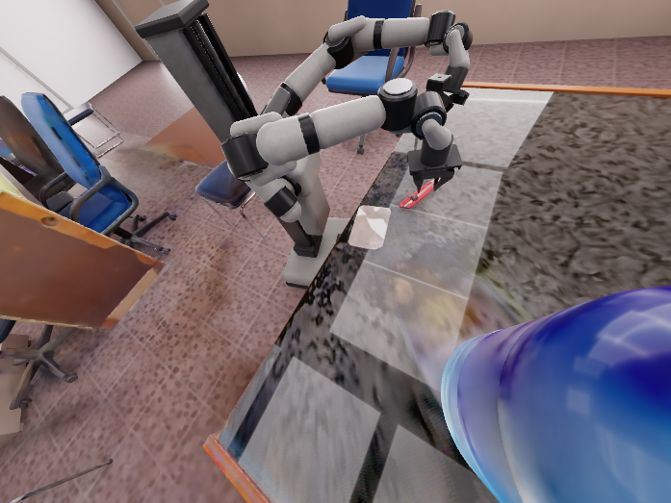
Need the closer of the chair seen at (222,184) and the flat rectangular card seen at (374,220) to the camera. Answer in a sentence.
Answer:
The nearer to the camera, of the chair seen at (222,184) and the flat rectangular card seen at (374,220), is the flat rectangular card.
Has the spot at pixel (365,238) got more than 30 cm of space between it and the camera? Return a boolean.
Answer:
True
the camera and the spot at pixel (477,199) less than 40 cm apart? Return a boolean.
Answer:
False
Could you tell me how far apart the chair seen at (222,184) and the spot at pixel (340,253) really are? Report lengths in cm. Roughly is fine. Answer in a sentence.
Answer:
The direct distance between the chair seen at (222,184) and the spot at pixel (340,253) works out to 113 cm.
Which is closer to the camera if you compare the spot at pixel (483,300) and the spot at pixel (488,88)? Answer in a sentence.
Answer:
Between the spot at pixel (483,300) and the spot at pixel (488,88), the lens is nearest to the spot at pixel (483,300).
